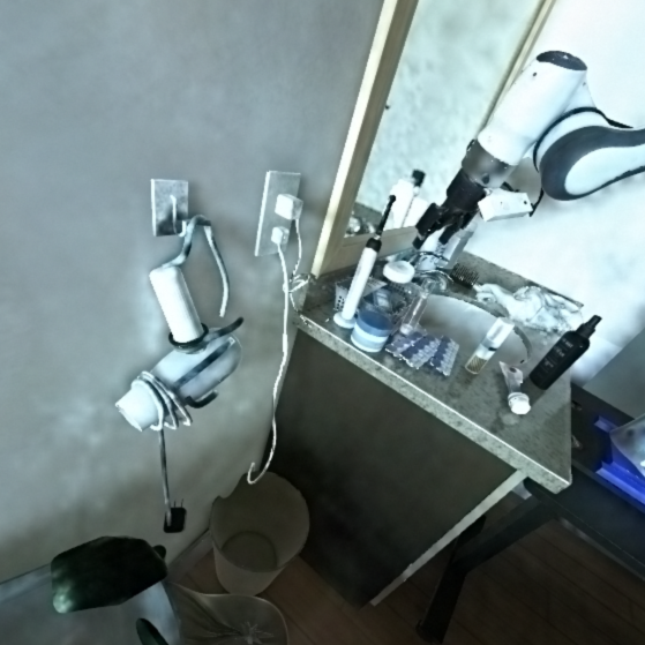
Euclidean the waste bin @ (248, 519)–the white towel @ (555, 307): 125.7 cm
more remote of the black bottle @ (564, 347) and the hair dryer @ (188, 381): the black bottle
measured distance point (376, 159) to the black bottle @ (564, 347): 53.2 cm
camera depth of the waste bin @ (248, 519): 103.3 cm
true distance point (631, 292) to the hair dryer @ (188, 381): 134.2 cm
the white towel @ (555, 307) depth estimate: 108.5 cm
